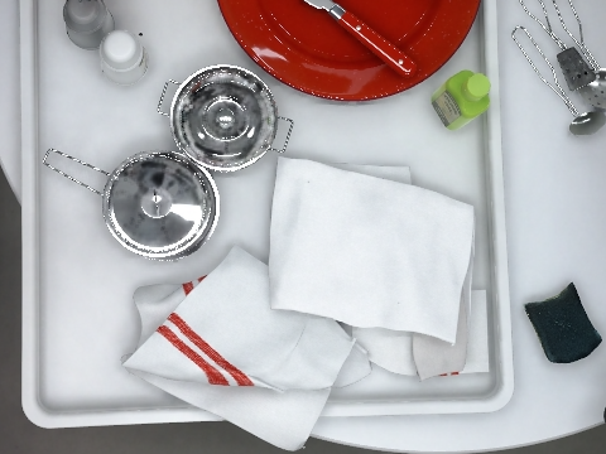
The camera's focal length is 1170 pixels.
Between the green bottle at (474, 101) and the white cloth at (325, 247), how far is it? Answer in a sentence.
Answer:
It's about 18.8 centimetres.
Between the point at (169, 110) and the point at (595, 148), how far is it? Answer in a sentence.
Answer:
It's about 41.2 centimetres.
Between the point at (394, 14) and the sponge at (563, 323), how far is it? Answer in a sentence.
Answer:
It's about 33.5 centimetres.
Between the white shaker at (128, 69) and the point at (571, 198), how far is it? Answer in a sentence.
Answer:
It's about 43.9 centimetres.
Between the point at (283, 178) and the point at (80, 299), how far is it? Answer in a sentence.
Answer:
It's about 21.9 centimetres.
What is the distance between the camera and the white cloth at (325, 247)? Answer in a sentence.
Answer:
It's roughly 106.9 centimetres from the lens.
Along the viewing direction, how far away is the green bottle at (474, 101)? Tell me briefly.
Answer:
102.7 centimetres, roughly.
